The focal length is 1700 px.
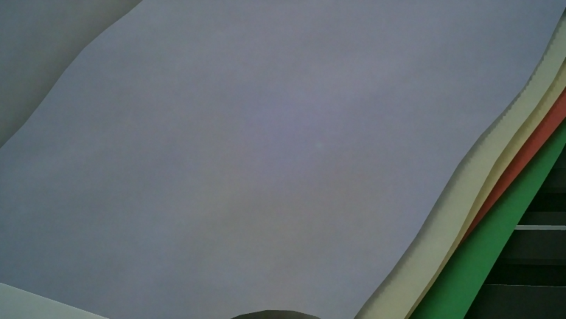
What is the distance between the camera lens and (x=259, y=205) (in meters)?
0.50

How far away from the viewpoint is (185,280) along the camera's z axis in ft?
1.57

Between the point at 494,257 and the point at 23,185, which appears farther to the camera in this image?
the point at 23,185

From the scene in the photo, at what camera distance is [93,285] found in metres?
0.50

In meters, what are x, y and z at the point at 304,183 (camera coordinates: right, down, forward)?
(0.006, 0.007, 0.500)

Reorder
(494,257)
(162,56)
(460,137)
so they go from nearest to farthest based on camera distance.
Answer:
(494,257)
(460,137)
(162,56)

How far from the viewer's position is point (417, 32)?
1.821 feet

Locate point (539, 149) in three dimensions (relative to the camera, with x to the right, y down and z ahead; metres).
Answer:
(0.073, -0.003, 0.486)

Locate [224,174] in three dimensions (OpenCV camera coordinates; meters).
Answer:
(-0.018, 0.005, 0.528)

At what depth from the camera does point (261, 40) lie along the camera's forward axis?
1.969 feet

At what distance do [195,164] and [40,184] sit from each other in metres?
0.06

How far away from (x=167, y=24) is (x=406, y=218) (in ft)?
0.70

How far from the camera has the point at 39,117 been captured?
62.8cm

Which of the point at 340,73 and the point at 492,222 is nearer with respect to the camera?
the point at 492,222

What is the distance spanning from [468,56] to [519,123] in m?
0.05

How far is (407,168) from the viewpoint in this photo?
48.3cm

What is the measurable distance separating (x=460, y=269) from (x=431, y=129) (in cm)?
5.9

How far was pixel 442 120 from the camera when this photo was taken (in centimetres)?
49.7

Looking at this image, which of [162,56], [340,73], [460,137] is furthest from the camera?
[162,56]

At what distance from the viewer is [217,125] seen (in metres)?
0.56

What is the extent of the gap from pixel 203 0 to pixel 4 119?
0.294 ft

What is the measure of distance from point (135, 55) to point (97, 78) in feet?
0.06

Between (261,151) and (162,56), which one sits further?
(162,56)
